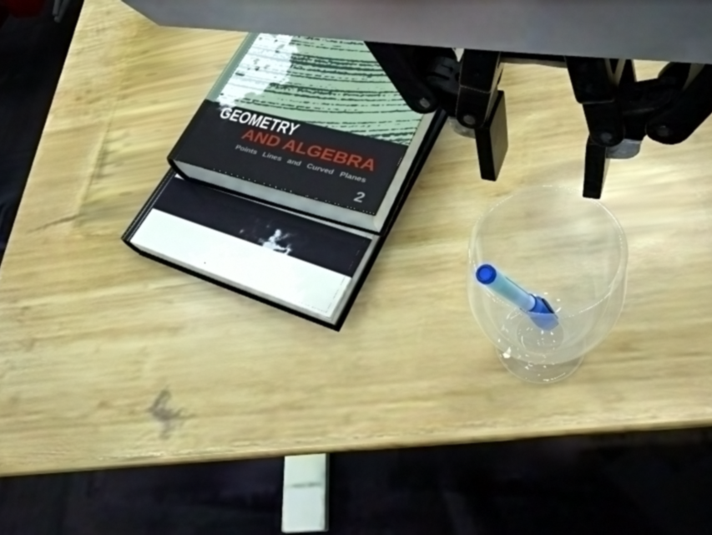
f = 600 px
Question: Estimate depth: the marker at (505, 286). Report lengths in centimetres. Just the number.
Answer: 29.7

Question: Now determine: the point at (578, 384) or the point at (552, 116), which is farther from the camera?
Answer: point at (552, 116)

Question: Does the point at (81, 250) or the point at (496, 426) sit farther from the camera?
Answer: point at (81, 250)

